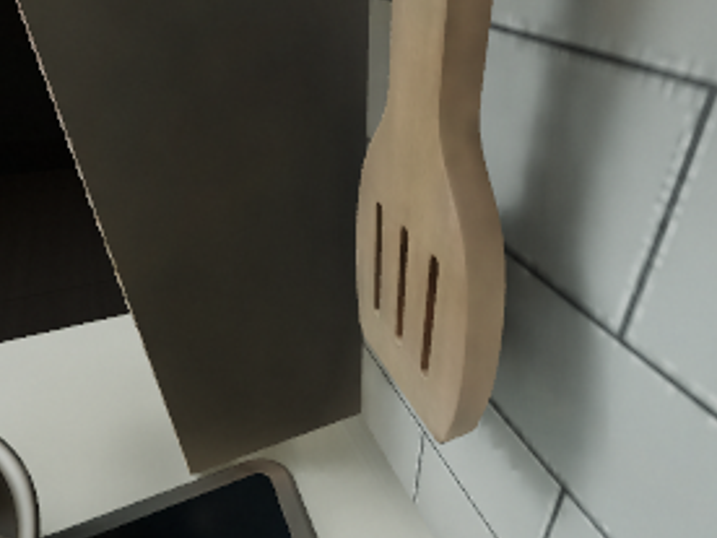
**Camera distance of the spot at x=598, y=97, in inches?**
around 2.8 in

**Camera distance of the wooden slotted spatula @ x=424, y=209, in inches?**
around 3.0 in

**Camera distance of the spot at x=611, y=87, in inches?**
around 2.7 in

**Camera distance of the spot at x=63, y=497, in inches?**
around 7.2 in

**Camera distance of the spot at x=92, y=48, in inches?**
around 4.6 in

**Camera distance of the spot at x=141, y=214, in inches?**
around 5.4 in

